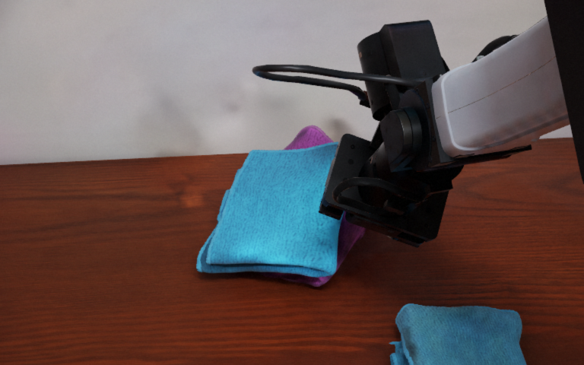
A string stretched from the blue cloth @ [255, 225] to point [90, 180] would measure 259 mm.
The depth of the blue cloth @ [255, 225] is 939 mm.
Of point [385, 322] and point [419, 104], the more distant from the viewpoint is point [385, 322].
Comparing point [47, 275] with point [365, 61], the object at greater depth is point [47, 275].
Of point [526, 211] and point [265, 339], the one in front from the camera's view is point [265, 339].
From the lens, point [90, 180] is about 1104 mm away.
